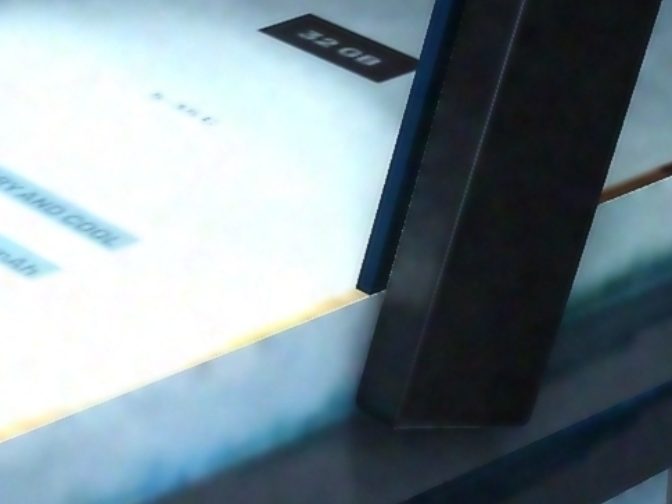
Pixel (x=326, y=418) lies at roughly 30 centimeters from the camera.
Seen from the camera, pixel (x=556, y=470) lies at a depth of 38 centimeters.
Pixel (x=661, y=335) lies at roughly 33 centimeters from the camera.
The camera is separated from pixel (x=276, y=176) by 32 centimeters.
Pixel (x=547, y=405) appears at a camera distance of 32 centimeters.
